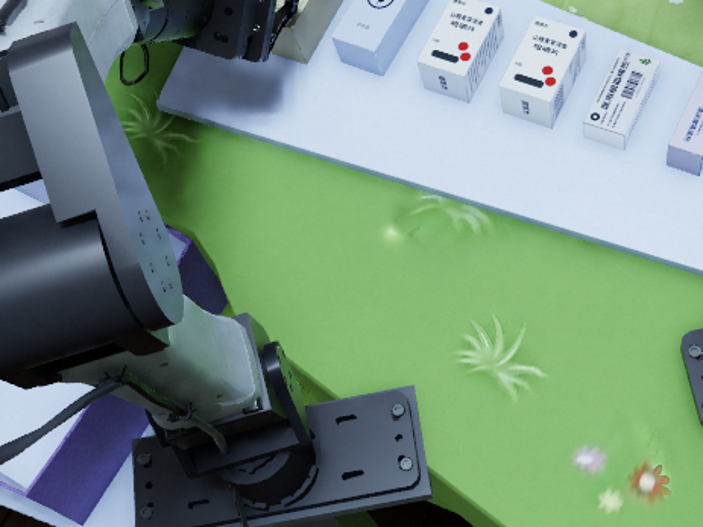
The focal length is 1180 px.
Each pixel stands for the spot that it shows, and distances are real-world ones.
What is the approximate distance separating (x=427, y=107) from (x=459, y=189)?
7.8cm

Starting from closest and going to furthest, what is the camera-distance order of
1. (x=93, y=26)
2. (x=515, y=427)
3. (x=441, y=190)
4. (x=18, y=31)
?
(x=18, y=31) → (x=93, y=26) → (x=515, y=427) → (x=441, y=190)

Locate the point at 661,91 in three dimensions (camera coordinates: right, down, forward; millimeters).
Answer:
(232, -129, 882)

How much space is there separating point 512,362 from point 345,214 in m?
0.177

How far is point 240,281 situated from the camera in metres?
0.902

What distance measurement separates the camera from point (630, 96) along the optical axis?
86.0 cm

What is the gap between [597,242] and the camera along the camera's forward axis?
0.848 meters

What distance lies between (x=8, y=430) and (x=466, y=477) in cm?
42.7

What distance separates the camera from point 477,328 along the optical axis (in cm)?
84.5

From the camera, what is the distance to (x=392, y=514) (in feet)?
4.519

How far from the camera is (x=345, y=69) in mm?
951

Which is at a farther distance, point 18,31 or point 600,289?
point 600,289

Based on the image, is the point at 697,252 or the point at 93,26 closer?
the point at 93,26

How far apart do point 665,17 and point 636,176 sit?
0.151 metres

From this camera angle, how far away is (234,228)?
0.923 meters

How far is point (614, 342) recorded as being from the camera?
81.9 centimetres

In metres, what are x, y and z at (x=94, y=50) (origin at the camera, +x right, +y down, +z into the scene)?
(-0.123, -0.102, 0.571)

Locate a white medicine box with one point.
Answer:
(459, 41)
